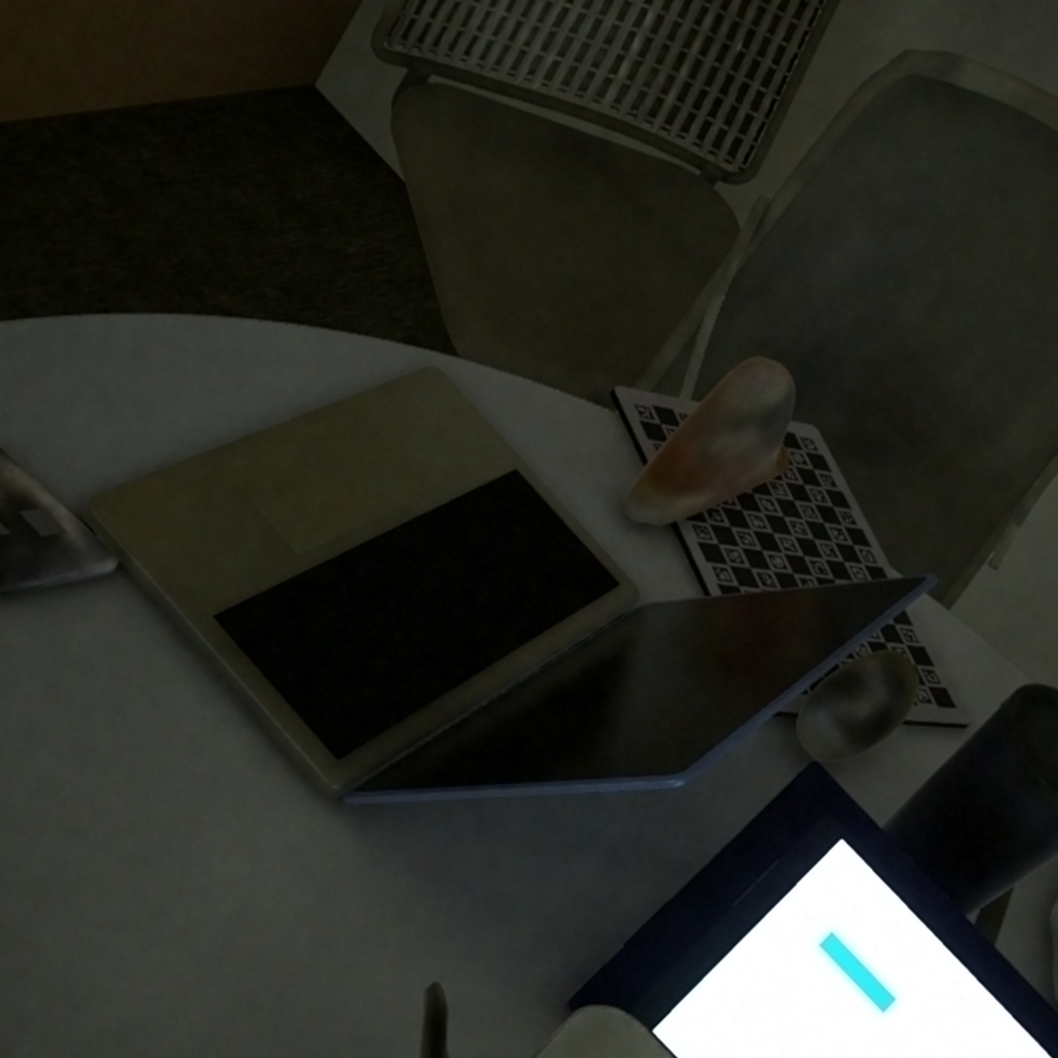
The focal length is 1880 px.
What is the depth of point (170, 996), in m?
0.881
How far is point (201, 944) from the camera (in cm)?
90.7
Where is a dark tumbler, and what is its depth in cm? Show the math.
Position in the image: (991, 834)
Endpoints: (939, 767), (1027, 876)
Size in the image = sqrt((1027 - 939)**2 + (876 - 767)**2) = 140 px
True size ~ 8.0 cm
Distance = focal length * true size / size in the image = 1880 * 8.0 / 140 = 107.4 cm
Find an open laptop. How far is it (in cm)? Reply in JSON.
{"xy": [430, 541], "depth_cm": 115.8}
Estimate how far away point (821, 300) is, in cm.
175.1
